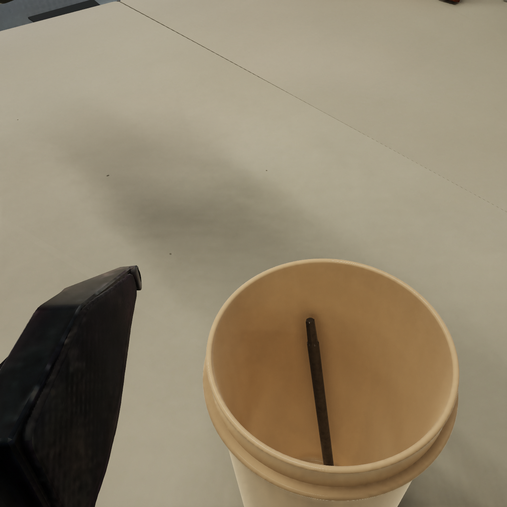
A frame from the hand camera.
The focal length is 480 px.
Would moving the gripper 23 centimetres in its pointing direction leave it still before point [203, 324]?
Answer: Nope.
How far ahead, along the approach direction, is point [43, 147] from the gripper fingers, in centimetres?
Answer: 29.5 centimetres ahead.
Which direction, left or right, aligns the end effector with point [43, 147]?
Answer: It's left for point [43, 147].
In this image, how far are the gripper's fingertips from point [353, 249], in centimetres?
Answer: It's 19.7 centimetres.
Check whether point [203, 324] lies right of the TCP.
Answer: Nope.
